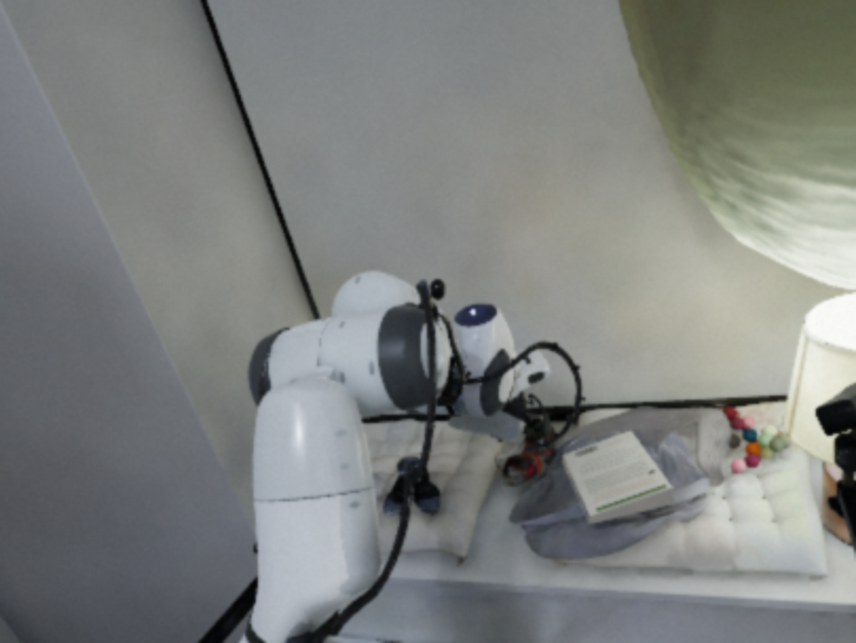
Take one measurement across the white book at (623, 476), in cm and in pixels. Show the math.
True span ≈ 14.0 cm
Edges: (577, 493), (656, 465)
Span in the image = √((656 - 577)² + (493 - 465)²) = 84 px
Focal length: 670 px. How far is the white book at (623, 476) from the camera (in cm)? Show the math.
Distance from the camera = focal length · true span / span in the image = 670 · 14.0 / 84 = 111.7 cm
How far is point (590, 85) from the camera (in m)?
1.146
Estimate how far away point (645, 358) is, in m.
1.372
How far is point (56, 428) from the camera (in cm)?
136.7
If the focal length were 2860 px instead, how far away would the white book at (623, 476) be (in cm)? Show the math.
Distance from the camera = focal length · true span / span in the image = 2860 · 14.0 / 84 = 476.7 cm
